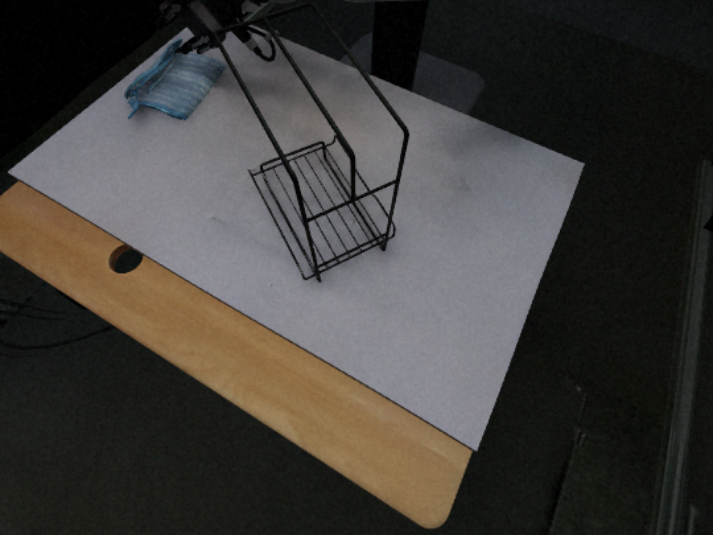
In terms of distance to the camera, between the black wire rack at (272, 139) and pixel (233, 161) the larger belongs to pixel (233, 161).
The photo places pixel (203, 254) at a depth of 0.55 metres.
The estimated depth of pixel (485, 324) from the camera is 0.52 metres.
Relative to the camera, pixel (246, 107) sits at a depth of 0.66 metres.
